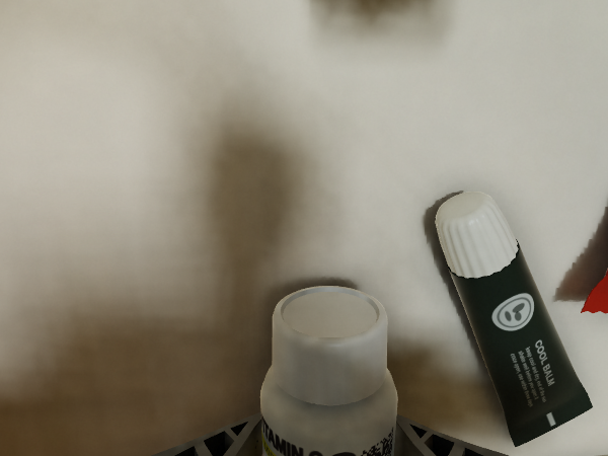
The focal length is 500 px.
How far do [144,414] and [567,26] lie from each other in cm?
13.3

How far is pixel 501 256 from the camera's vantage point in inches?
4.07

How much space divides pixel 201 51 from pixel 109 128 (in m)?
0.025

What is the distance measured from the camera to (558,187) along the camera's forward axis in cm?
11.8

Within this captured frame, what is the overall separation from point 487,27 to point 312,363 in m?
0.078

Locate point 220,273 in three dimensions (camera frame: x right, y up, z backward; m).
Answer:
(-0.019, -0.010, -0.116)

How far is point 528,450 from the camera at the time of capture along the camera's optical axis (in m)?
0.142

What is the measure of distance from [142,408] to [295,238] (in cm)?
5.8

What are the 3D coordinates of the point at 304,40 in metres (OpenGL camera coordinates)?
(0.000, 0.038, -0.102)

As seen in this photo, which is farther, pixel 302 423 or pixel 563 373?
pixel 563 373

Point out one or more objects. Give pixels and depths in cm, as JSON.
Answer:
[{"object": "dark green small tube", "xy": [505, 345], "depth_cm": 11.5}]

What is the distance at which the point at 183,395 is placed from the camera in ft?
0.409

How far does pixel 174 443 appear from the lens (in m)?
0.129

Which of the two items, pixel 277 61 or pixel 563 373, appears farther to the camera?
pixel 563 373

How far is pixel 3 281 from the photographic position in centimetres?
11.1

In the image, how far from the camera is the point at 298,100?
0.106 meters

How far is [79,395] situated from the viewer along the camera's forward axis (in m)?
0.122

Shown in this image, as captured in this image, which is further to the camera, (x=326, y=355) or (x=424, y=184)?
(x=424, y=184)
